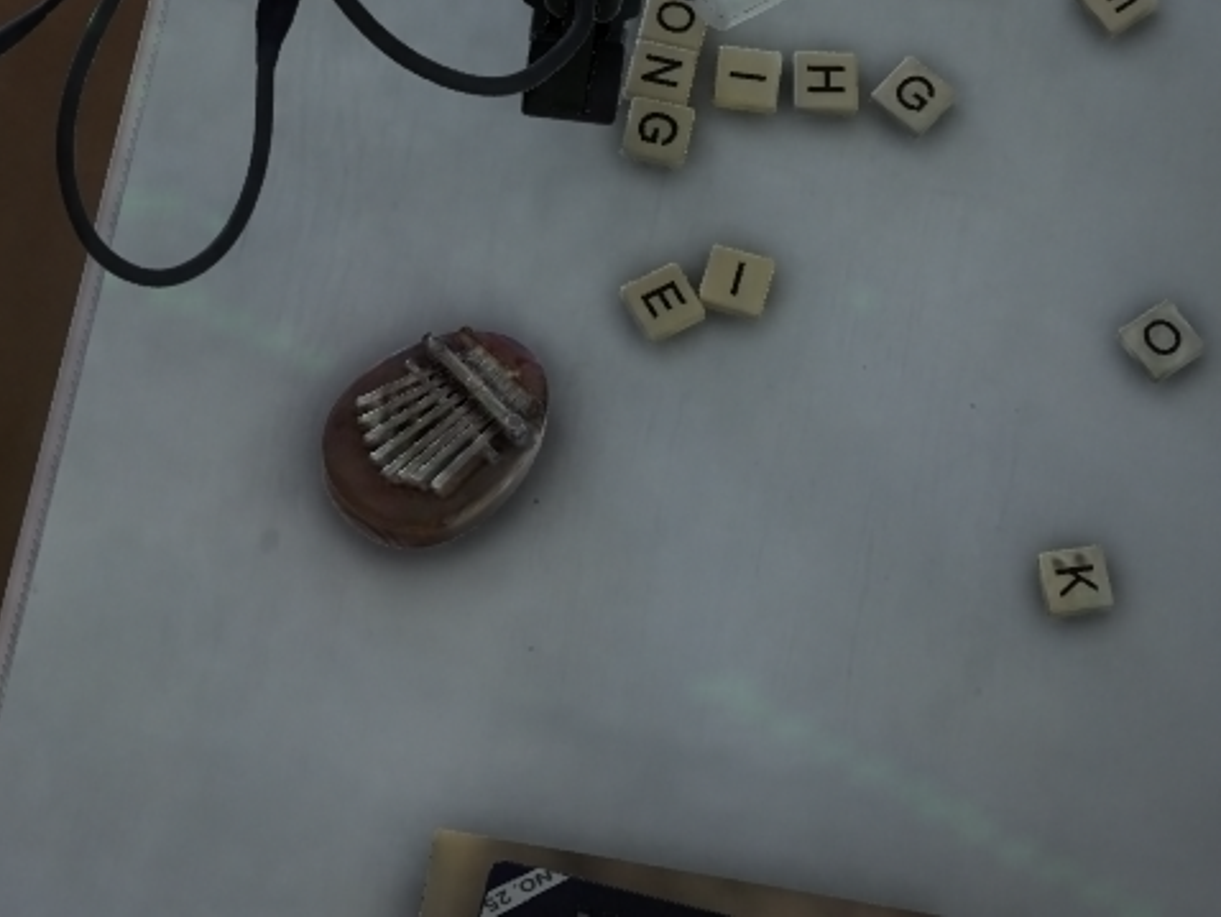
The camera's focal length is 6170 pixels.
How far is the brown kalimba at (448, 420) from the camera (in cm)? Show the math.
Actual span ≈ 7.4 cm
Endpoints: (347, 522), (524, 345)
Apparent span = sqrt((524 - 347)^2 + (522 - 345)^2) = 250 px
Distance from the camera = focal length * actual span / apparent span = 6170 * 7.4 / 250 = 182.6 cm
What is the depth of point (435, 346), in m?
1.79
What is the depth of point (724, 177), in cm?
184.7
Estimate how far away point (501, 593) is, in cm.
178.9
